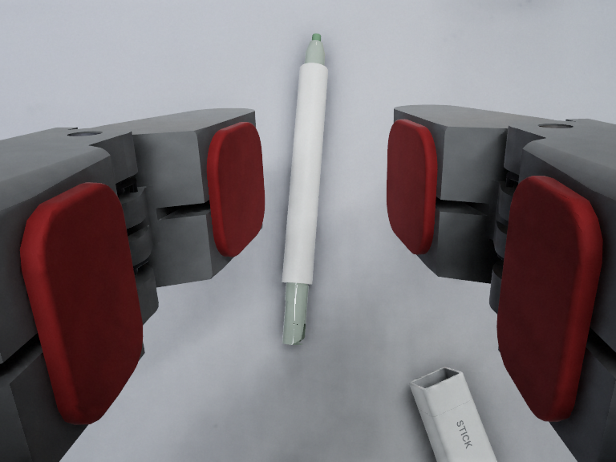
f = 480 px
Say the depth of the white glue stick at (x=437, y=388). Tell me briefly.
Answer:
Roughly 18.9 centimeters from the viewpoint.
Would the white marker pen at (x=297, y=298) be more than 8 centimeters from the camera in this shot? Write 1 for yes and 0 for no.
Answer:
1
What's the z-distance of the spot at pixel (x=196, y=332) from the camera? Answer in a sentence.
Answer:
It's about 19.6 centimeters away.
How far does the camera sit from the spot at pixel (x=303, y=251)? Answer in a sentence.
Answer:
The camera is 19.4 centimeters from the spot at pixel (x=303, y=251).
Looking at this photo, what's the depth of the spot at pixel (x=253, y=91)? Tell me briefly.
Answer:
Depth: 21.1 centimeters.
